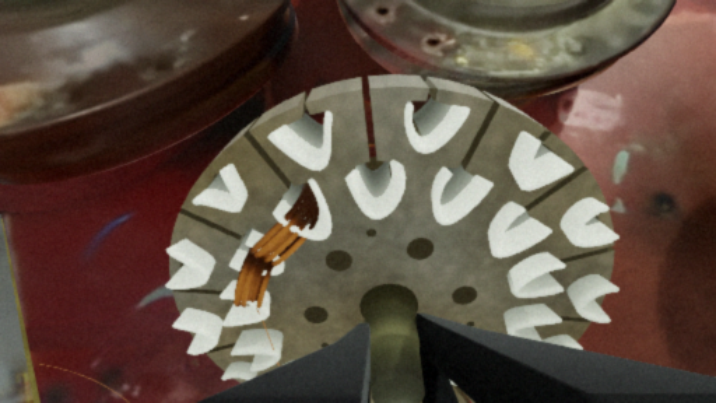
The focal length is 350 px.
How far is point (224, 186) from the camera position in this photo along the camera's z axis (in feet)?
0.314

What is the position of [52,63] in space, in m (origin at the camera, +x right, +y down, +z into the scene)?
(-0.130, -0.058, 0.149)

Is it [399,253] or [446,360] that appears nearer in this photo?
[446,360]

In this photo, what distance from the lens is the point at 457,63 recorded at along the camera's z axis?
0.196 metres

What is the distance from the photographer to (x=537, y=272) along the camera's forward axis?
98mm

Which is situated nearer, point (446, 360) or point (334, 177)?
point (446, 360)

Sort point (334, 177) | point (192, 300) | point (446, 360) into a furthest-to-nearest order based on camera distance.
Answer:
point (192, 300) > point (334, 177) > point (446, 360)

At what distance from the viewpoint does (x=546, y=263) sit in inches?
3.89

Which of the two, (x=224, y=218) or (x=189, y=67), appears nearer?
(x=224, y=218)

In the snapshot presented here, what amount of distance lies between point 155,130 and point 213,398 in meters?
0.157

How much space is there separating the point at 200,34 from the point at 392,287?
0.147m

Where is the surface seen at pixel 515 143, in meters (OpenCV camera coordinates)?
(0.039, -0.014, 0.087)

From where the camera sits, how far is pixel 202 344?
116 millimetres

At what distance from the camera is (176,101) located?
16.3cm

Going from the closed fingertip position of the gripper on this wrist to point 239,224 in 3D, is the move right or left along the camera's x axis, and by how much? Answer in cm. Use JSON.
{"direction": "left", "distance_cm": 4.3}

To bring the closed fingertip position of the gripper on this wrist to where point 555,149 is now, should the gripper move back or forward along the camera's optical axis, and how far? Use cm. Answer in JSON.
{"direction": "back", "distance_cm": 1.8}

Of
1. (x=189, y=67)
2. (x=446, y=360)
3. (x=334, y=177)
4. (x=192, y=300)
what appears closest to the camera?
(x=446, y=360)

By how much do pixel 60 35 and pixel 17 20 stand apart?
0.074ft

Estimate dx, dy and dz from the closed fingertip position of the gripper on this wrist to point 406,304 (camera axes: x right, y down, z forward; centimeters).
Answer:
(0.5, -1.0, 0.1)

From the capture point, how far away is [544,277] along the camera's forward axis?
0.106m

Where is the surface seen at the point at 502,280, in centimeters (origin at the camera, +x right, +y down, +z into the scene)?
(4.5, 2.5, 11.0)

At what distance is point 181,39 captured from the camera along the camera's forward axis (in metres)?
0.162

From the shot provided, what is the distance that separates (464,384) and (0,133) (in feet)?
0.621

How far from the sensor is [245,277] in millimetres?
98

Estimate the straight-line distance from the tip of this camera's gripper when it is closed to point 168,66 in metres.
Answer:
0.146

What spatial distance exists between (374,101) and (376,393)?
0.235ft

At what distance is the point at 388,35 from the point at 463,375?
190mm
